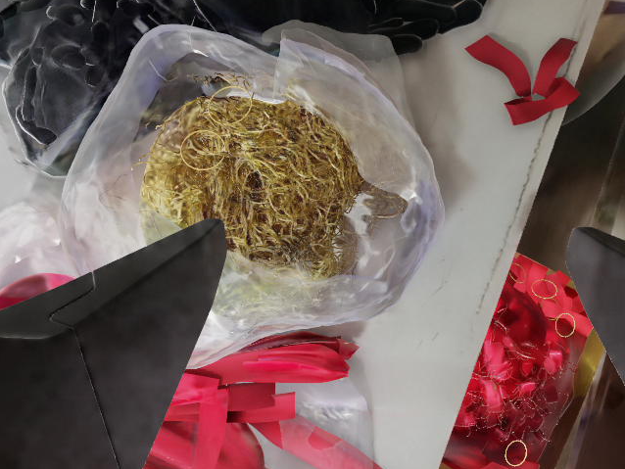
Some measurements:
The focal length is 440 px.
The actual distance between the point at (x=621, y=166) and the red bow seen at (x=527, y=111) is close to 21 in.
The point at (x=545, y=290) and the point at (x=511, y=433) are 7 in apart.
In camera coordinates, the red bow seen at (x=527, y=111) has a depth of 13 in.
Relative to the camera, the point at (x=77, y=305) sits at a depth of 3 in.
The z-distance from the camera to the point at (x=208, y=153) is 12 in.
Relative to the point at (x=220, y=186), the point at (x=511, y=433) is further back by 7 in.
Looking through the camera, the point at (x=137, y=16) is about 13 in away.
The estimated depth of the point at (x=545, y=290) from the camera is 21 in.
